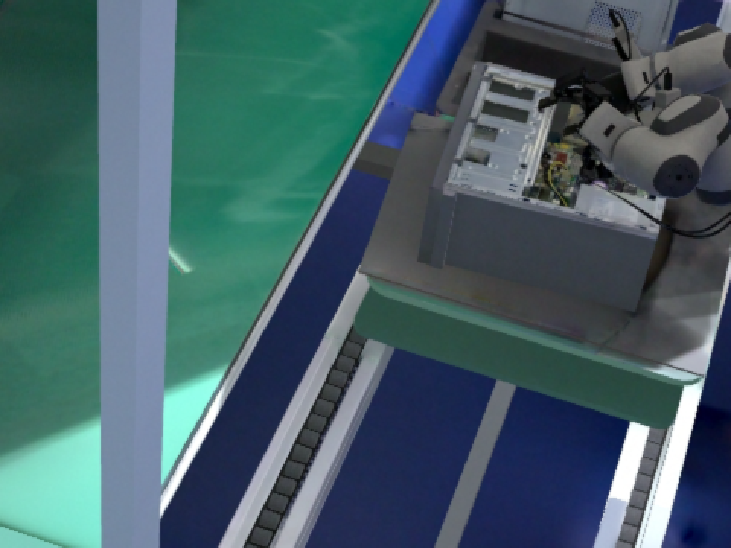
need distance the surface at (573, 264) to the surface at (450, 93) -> 0.56 m
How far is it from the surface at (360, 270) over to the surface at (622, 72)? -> 0.56 m
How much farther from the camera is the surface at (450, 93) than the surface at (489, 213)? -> 0.44 m
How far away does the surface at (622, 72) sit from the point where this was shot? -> 2.95 m
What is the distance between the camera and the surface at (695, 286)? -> 2.97 m
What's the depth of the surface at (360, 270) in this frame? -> 2.91 m
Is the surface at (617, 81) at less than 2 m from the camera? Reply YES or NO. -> NO
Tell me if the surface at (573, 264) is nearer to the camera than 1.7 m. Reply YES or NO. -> NO
